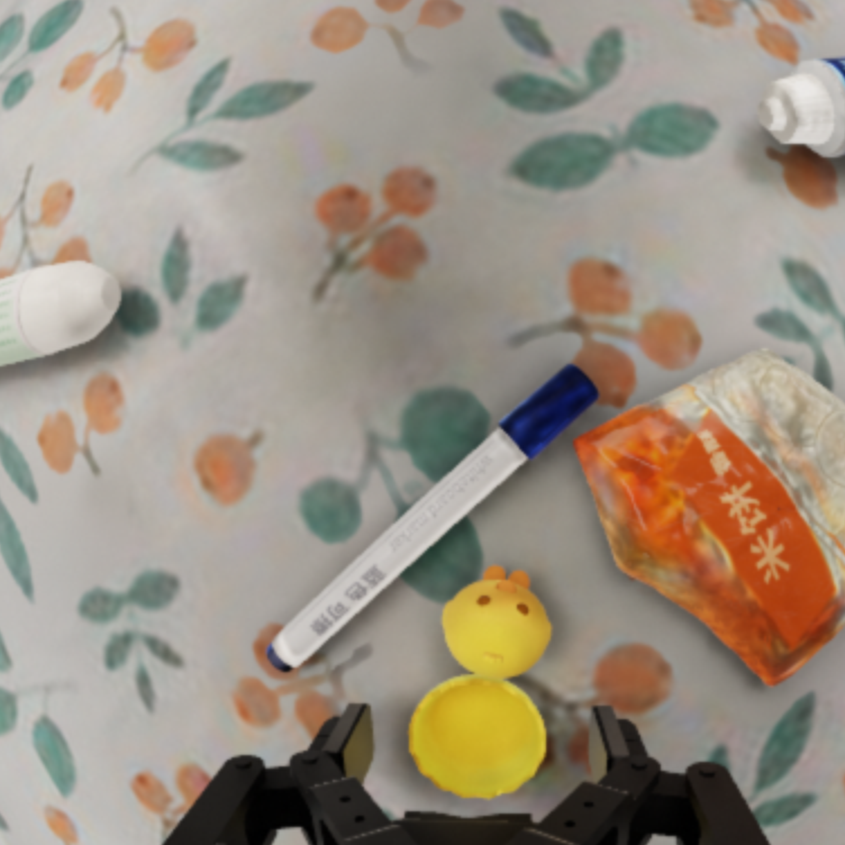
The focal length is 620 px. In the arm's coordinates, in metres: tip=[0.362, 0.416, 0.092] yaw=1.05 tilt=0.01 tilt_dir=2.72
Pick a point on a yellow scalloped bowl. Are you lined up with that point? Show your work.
Yellow scalloped bowl: pixel (484, 738)
Spot straight below the gripper: (481, 711)
Error right in the image: about 0.001 m
Error up in the image: about -0.011 m
Image right, in the arm's axes = (cos(yaw), sin(yaw)) = (cos(1.05), sin(1.05)) = (0.498, 0.867)
Image up, in the arm's axes = (-sin(yaw), cos(yaw)) = (-0.867, 0.498)
Move = error right * image right + error up * image up = 0.001 * (0.498, 0.867) + (-0.011) * (-0.867, 0.498) = (0.010, -0.005) m
Goal = tip + move = (0.362, 0.416) + (0.010, -0.005) = (0.372, 0.411) m
Length of the move = sqrt(0.010^2 + (-0.005)^2) = 0.011 m
Lined up (within 0.02 m)? 0.011 < 0.02, so yes
